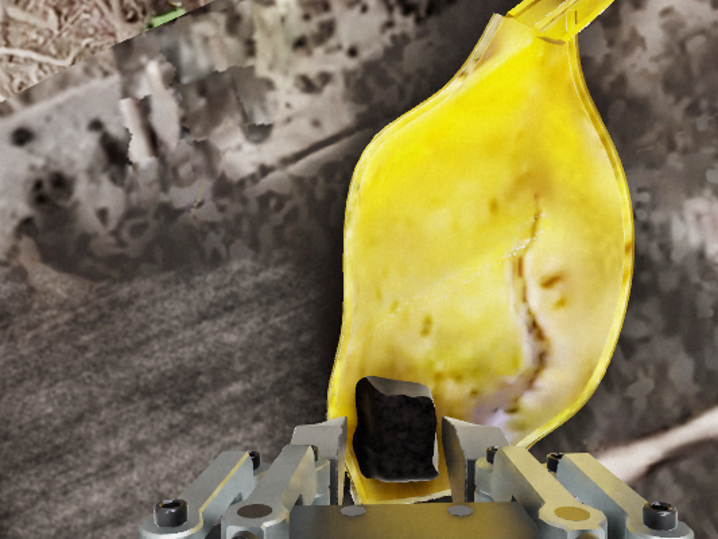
depth of the black chunk seen at 404,454
Measure in metres. Digits only. 0.229
From the camera, how far is pixel 156,329, in metres? Digits only. 0.249
How far from the camera would you say pixel 221,340 is, in metres? Digits only. 0.249
How far away from the viewer does pixel 528,503 sit, in metres? Digits only. 0.134
From where this photo was taken, how far away is pixel 451,408, in metres? Digits only. 0.246
how far between pixel 715,197 and the black chunk seen at 404,454
Measure in metres. Digits only. 0.132
Checking: how far is pixel 107,189 from my camera right now, in metres? Digits only. 0.246
